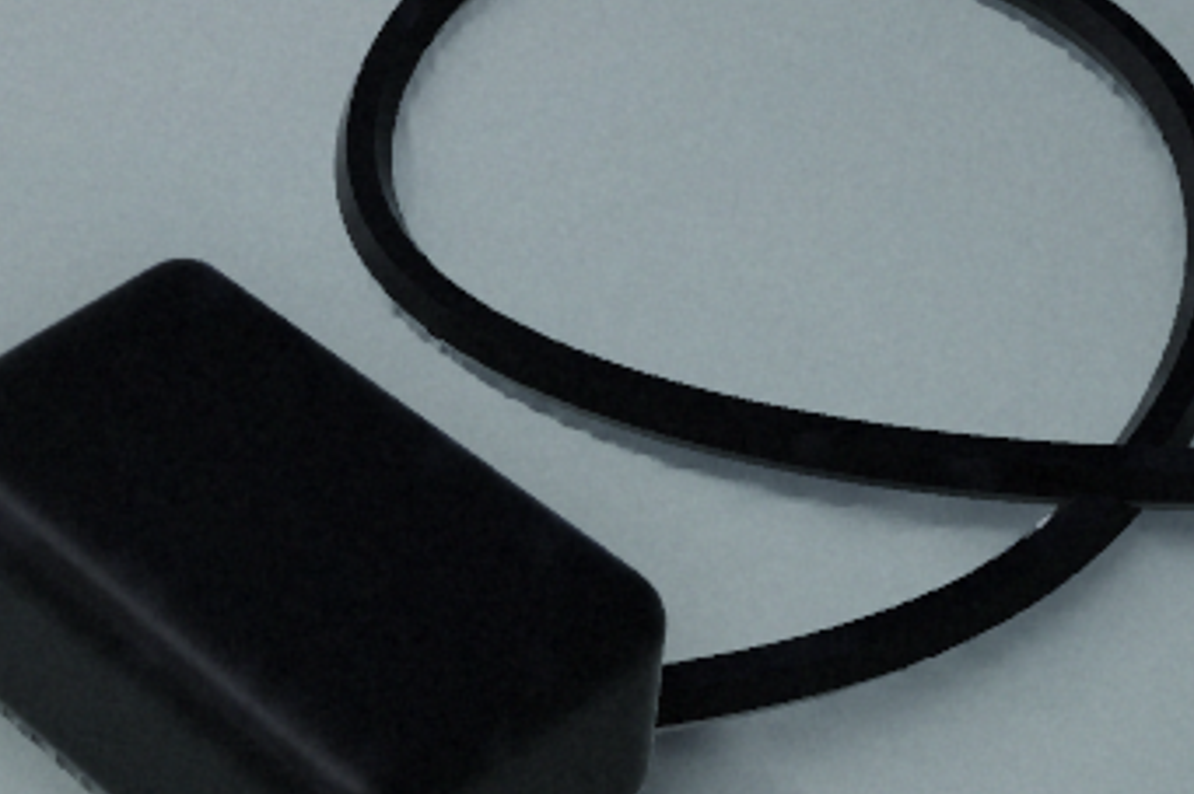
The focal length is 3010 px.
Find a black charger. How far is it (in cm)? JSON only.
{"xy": [411, 655], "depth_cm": 18.9}
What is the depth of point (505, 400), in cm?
23.8
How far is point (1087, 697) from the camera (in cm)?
21.9
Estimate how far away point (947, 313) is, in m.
0.246
